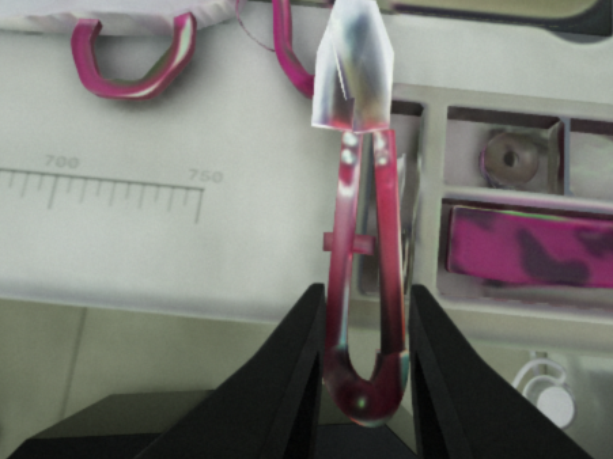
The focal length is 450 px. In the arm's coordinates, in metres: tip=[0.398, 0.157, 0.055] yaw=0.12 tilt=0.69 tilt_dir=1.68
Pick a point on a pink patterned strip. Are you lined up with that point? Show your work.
Pink patterned strip: pixel (610, 246)
Spot straight below the gripper: (365, 288)
Offset right in the image ≈ 0.088 m
Offset up in the image ≈ 0.016 m
Image right, in the arm's axes = (cos(yaw), sin(yaw)) = (cos(0.12), sin(0.12)) = (0.993, 0.120)
Image up, in the arm's axes = (-sin(yaw), cos(yaw)) = (-0.120, 0.993)
Move = offset right × image right + offset up × image up = 0.088 × (0.993, 0.120) + 0.016 × (-0.120, 0.993) = (0.085, 0.026) m
Target = tip + move = (0.398, 0.157) + (0.085, 0.026) = (0.483, 0.183) m
Distance to move = √(0.085² + 0.026²) = 0.089 m
Lined up (within 0.02 m)? 0.089 ≥ 0.02, so no
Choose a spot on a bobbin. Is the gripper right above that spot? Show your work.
Bobbin: pixel (511, 177)
Spot straight below the gripper: (365, 288)
Offset right in the image ≈ 0.053 m
Offset up in the image ≈ 0.040 m
Image right, in the arm's axes = (cos(yaw), sin(yaw)) = (cos(0.12), sin(0.12)) = (0.993, 0.120)
Image up, in the arm's axes = (-sin(yaw), cos(yaw)) = (-0.120, 0.993)
Move = offset right × image right + offset up × image up = 0.053 × (0.993, 0.120) + 0.040 × (-0.120, 0.993) = (0.048, 0.046) m
Target = tip + move = (0.398, 0.157) + (0.048, 0.046) = (0.446, 0.203) m
Distance to move = √(0.048² + 0.046²) = 0.066 m
Lined up (within 0.02 m)? 0.066 ≥ 0.02, so no
